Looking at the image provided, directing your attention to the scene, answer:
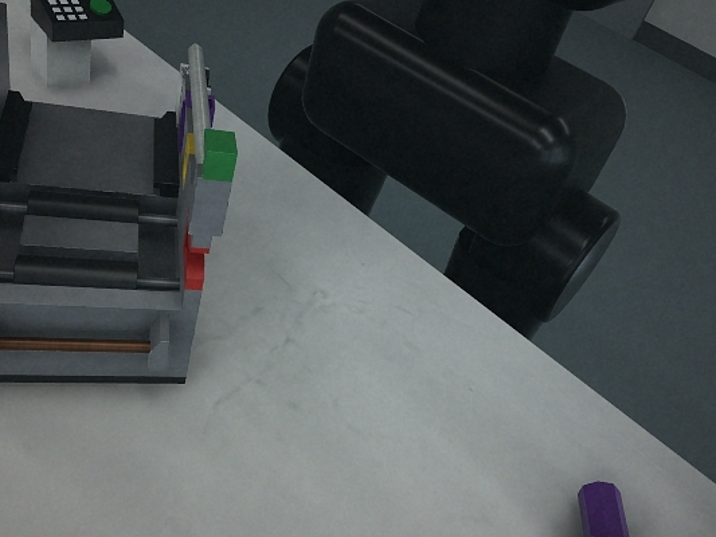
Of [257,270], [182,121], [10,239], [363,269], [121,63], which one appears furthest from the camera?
[121,63]

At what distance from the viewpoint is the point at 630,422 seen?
0.441 m

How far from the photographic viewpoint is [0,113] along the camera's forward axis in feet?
1.244

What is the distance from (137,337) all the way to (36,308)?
0.047 meters

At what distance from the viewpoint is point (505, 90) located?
1.863 feet

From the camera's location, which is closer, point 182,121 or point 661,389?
point 182,121

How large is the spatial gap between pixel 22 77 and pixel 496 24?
36.5 cm

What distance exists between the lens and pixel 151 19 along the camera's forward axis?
230.8cm

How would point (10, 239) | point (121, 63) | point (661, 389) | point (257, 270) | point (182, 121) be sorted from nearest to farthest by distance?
point (10, 239) < point (182, 121) < point (257, 270) < point (121, 63) < point (661, 389)

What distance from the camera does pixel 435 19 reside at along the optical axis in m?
0.583

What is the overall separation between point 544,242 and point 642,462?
0.235 m

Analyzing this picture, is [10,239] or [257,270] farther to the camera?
[257,270]

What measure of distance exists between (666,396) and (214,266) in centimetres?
145.7

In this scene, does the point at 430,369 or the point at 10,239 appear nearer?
the point at 10,239

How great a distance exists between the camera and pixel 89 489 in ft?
1.036

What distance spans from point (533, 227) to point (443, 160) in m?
0.094

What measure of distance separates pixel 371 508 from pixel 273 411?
0.233 ft

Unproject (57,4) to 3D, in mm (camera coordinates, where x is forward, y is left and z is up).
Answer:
(505, 213, 187)

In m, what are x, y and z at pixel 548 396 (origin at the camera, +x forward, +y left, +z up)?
(0.438, -0.117, -0.079)

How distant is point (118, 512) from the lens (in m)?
0.312

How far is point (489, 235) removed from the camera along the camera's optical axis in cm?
60.7

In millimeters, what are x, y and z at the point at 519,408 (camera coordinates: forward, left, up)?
(423, -96, -83)

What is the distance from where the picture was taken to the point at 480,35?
565mm
